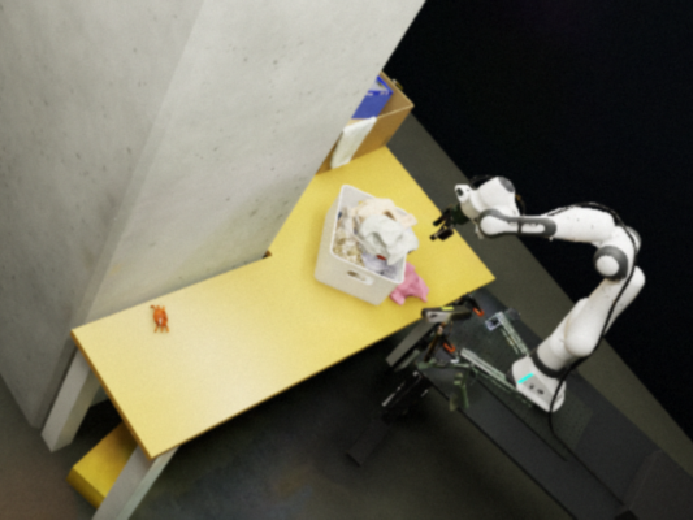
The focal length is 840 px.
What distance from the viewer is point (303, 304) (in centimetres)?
292.8

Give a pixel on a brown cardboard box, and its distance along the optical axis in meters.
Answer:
[386,129], 3.518 meters

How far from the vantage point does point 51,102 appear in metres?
2.233

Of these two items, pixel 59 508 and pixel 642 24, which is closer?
pixel 59 508

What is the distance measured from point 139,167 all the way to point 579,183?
10.355ft

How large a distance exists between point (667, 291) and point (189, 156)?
124.87 inches

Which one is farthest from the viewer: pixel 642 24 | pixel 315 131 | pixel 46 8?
pixel 642 24

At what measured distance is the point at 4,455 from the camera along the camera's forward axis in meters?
2.884

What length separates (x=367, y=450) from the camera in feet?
11.453

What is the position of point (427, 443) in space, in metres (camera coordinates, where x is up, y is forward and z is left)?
(-0.821, 3.760, -0.359)

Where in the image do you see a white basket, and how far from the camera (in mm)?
(332, 268), 2957 mm

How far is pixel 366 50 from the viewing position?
2232 millimetres

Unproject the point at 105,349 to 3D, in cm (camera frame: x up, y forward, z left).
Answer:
(-26.3, 247.2, 71.0)

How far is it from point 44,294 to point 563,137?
3.034 metres

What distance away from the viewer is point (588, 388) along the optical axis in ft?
10.969

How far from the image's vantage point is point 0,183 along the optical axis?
2.596 metres

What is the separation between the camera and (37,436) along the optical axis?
117.21 inches

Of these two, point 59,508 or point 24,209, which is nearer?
point 24,209

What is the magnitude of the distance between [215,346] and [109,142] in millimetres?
821
